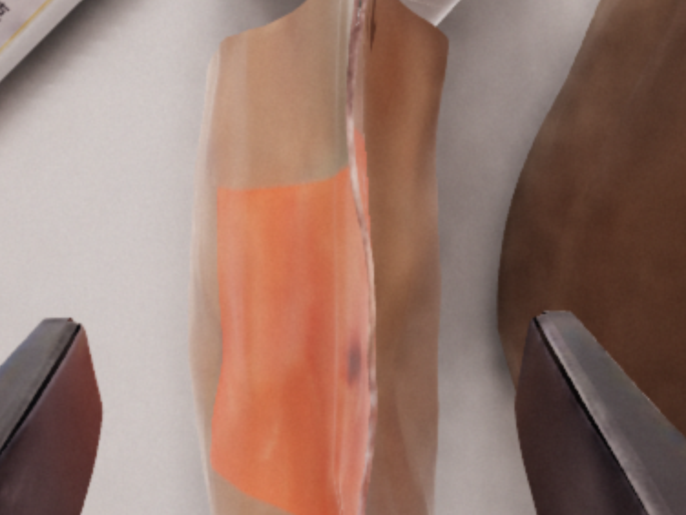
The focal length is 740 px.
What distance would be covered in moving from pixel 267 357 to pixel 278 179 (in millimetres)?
34

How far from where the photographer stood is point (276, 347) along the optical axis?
0.455 feet

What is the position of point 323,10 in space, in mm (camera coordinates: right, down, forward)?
(-3, -42, 126)

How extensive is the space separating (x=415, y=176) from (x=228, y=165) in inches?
1.51

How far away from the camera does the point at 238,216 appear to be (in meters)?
0.143

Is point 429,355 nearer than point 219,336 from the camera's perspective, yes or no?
No

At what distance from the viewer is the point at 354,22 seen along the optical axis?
0.093 metres

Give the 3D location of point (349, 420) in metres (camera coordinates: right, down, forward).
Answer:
(0.001, 0.025, 0.114)

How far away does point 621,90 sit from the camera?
0.708ft

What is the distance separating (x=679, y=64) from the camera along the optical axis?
18.2 centimetres

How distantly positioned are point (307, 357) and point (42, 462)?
0.167 feet

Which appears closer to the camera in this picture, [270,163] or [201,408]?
[270,163]

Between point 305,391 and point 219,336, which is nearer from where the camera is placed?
point 305,391

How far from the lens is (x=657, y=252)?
16.6 centimetres

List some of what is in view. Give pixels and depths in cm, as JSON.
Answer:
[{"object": "pouch", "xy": [351, 404], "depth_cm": 11.4}]

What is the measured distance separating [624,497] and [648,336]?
0.309 feet

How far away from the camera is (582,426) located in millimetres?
92

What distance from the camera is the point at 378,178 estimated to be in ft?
0.456
